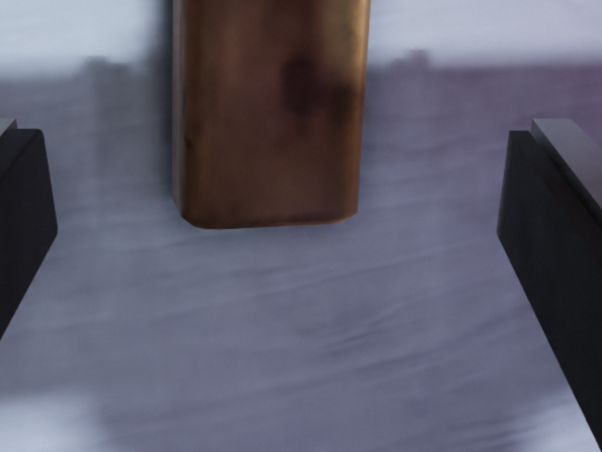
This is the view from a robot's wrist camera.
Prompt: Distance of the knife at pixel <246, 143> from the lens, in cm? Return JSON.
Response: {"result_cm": 12.7}

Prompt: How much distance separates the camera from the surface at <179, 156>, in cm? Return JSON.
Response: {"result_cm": 13.2}

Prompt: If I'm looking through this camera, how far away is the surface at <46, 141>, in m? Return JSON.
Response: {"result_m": 0.142}

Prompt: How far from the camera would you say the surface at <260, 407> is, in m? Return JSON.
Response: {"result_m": 0.169}

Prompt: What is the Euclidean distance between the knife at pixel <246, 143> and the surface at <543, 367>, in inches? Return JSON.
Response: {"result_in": 3.9}

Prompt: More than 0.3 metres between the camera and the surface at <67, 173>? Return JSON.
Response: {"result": false}

